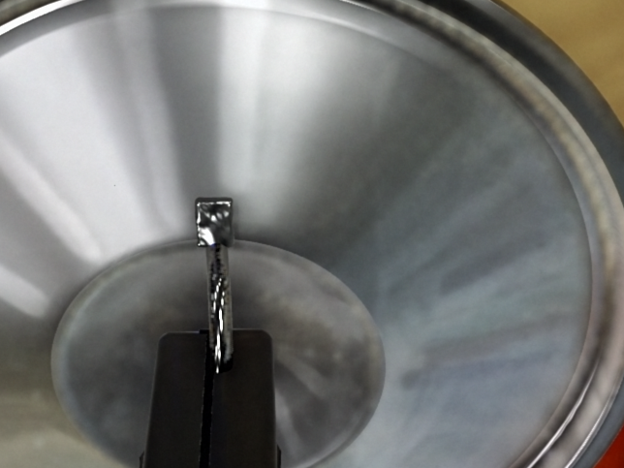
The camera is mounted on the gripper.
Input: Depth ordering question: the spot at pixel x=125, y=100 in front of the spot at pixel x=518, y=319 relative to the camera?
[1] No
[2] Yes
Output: [2] Yes
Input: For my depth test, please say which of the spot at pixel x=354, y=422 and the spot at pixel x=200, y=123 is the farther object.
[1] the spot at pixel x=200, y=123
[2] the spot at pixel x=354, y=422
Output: [2] the spot at pixel x=354, y=422
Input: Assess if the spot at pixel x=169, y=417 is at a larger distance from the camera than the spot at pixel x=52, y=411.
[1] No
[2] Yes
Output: [1] No
